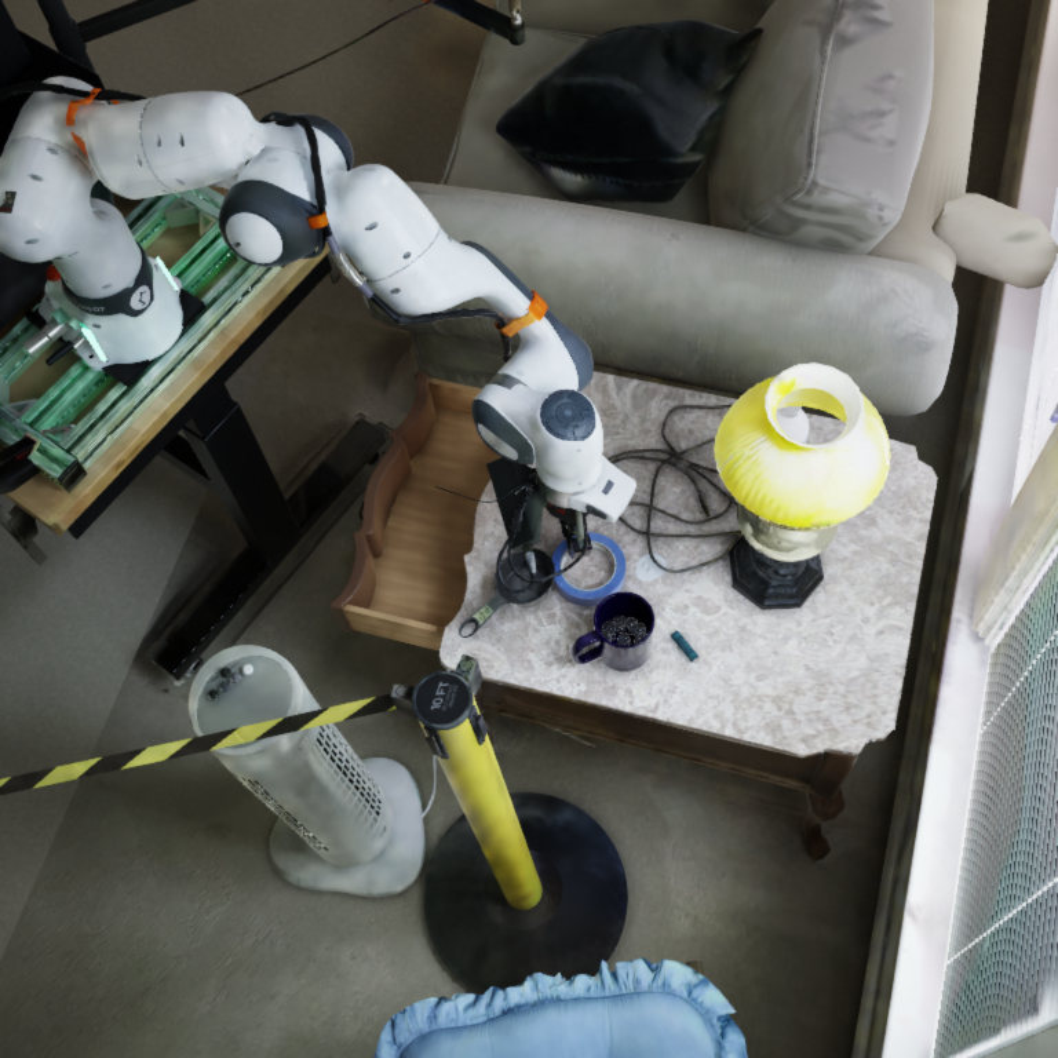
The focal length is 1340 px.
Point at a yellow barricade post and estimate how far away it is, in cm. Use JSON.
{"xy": [524, 912], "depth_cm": 222.6}
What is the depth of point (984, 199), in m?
2.053
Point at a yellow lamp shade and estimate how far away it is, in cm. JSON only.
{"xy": [784, 464], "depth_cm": 156.1}
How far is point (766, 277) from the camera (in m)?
1.979
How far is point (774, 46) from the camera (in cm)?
205.8
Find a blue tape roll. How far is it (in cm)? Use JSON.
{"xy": [569, 594], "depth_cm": 191.6}
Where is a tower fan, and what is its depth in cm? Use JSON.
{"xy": [334, 835], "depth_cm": 207.8}
